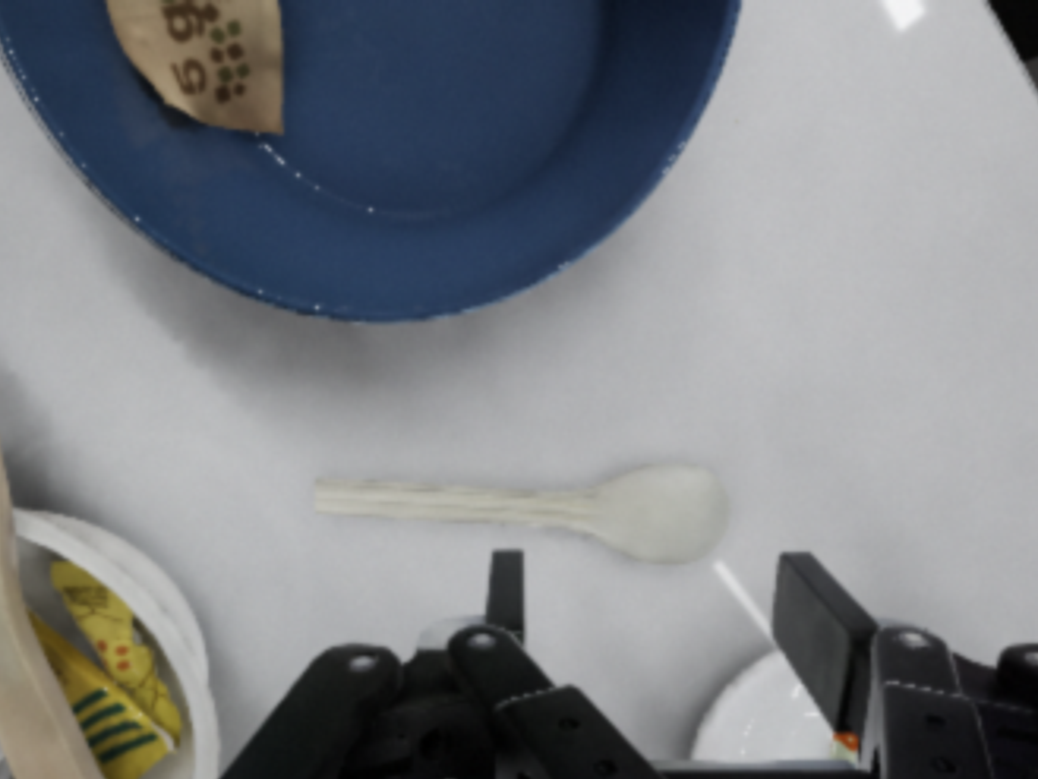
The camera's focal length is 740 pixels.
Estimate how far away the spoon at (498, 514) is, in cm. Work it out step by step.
Actual size ≈ 15.1 cm
Opposite edges: (315, 514), (731, 514)
Size in pixels = 731 − 315 = 416 px
Depth = focal length × actual size / size in pixels = 740 × 15.1 / 416 = 26.9 cm
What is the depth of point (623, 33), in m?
0.215
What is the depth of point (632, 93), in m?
0.207
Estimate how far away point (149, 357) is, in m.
0.254
